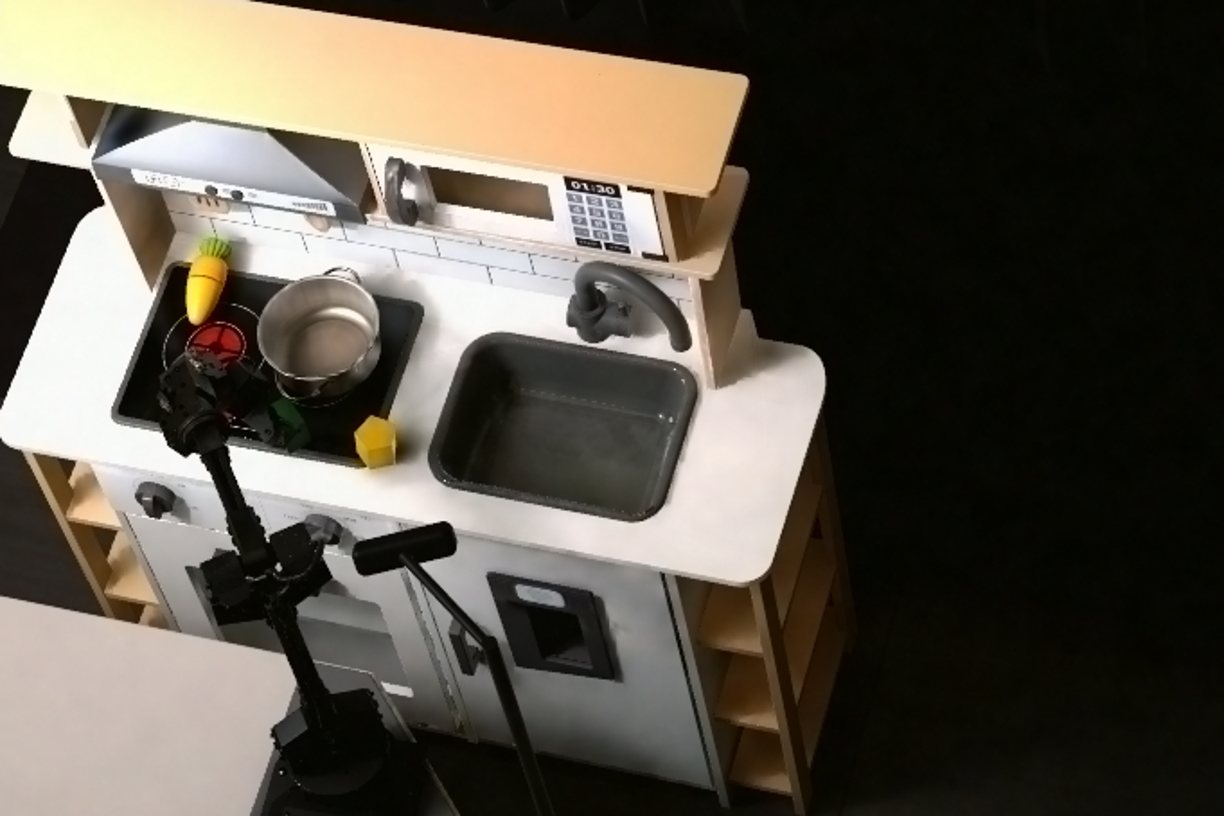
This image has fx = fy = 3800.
How far away from the viewer does the silver pot sit? Measure in metres. Tell me briefly.
=> About 3.80 m.
From this vantage point, how far off is the microwave at (x=610, y=225)? Measure in metres. Tell me briefly.
=> Estimated at 3.43 m.
Ignore everything else; how wide is the silver pot? Measure in metres. Tell me briefly.
=> Roughly 0.12 m.
What's the camera depth reading for the tap spout? Measure in metres. Tell me briefly.
=> 3.62 m or so.
